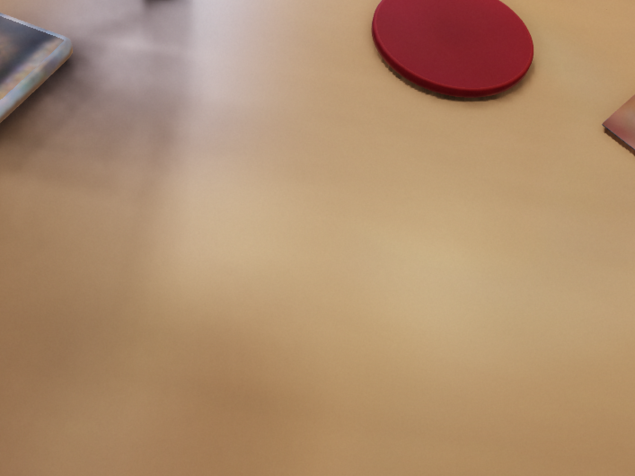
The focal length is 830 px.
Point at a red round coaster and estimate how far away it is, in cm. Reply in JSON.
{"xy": [458, 55], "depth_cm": 44.3}
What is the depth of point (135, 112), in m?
0.400
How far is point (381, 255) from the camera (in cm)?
36.0
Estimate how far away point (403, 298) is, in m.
0.346
